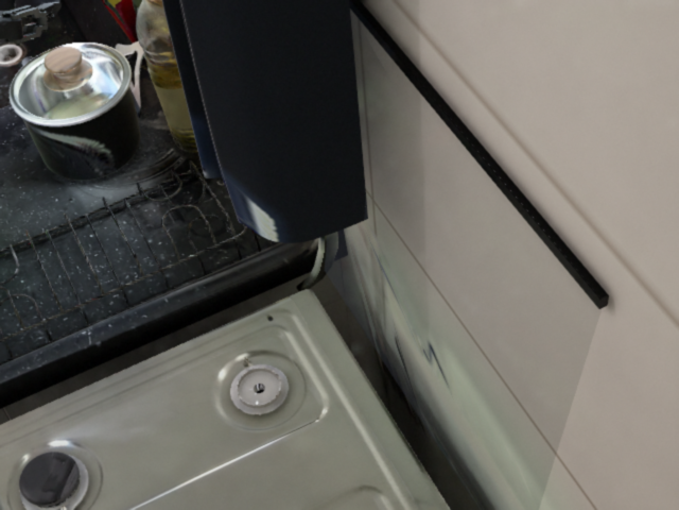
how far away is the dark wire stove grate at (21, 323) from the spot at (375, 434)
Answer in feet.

1.6 ft

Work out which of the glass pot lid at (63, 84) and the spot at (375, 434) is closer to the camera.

The spot at (375, 434)

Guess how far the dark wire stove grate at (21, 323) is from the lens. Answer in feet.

4.8 ft

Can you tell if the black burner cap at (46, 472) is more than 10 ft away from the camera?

No

